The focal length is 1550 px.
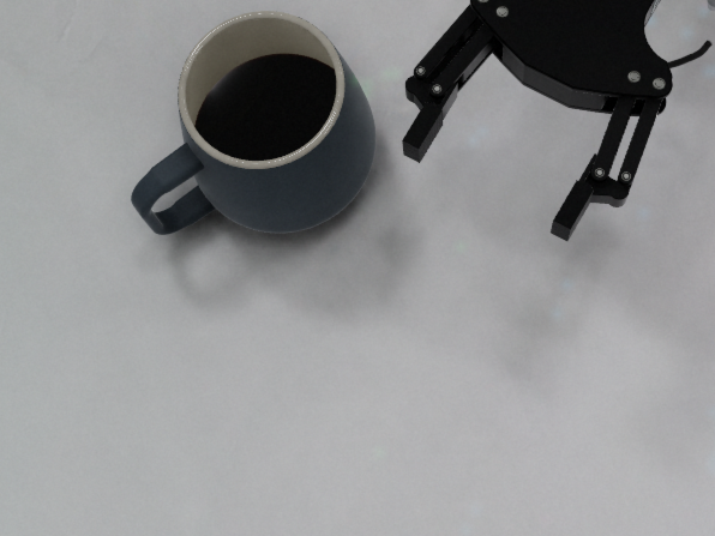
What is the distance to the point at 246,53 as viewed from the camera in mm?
757

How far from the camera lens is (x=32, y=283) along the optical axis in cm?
77.4

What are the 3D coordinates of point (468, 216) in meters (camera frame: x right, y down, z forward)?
(0.054, -0.025, 0.762)

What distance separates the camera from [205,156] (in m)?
0.698

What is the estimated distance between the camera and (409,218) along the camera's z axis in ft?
2.508

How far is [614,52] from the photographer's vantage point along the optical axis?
2.103 ft

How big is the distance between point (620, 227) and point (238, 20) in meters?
0.208

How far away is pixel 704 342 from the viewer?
735 millimetres

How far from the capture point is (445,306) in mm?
751

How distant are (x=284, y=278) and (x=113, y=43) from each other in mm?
159

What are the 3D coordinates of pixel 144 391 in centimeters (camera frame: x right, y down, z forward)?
(-10.4, 6.0, 75.3)

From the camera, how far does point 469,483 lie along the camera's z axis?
0.727m

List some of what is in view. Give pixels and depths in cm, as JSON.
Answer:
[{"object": "dark blue mug", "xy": [290, 158], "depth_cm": 68.8}]
